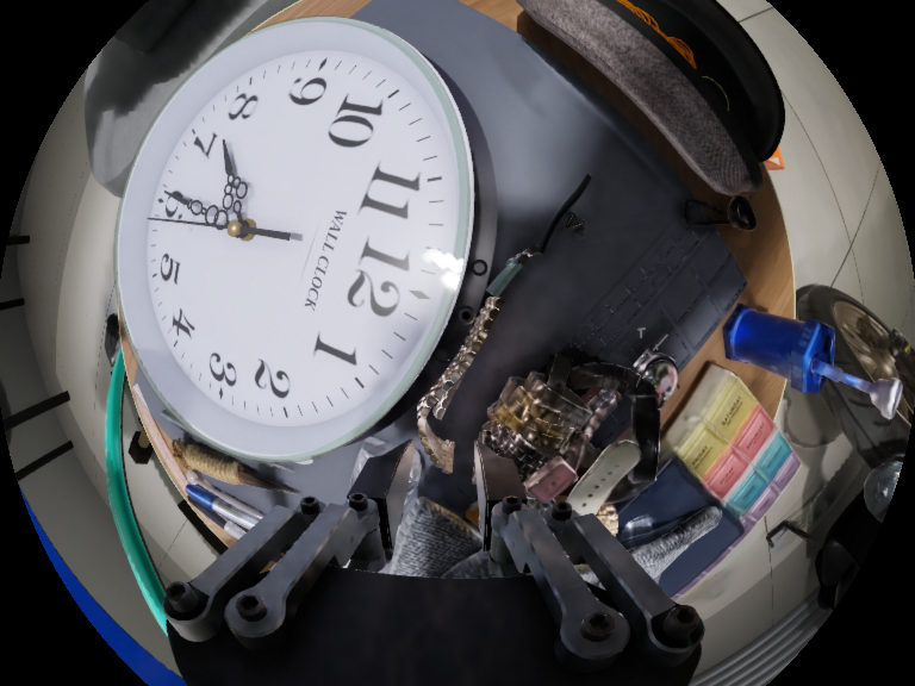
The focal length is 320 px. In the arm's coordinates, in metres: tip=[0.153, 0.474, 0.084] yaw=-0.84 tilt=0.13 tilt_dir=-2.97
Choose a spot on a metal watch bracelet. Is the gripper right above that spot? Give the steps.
Metal watch bracelet: pixel (444, 450)
Spot straight below the gripper: (449, 420)
Offset right in the picture ≈ -0.001 m
Offset up in the picture ≈ -0.009 m
Picture right, in the arm's axes = (cos(yaw), sin(yaw)) = (cos(-0.84), sin(-0.84)) = (0.667, -0.745)
Picture up, in the arm's axes = (-sin(yaw), cos(yaw)) = (0.745, 0.667)
Move = offset right × picture right + offset up × picture up = -0.001 × (0.667, -0.745) + (-0.009) × (0.745, 0.667) = (-0.007, -0.005) m
Goal = tip + move = (0.153, 0.474) + (-0.007, -0.005) = (0.146, 0.469) m
Distance to move = √((-0.007)² + (-0.005)²) = 0.009 m
Lined up (within 0.02 m)? 0.009 < 0.02, so yes
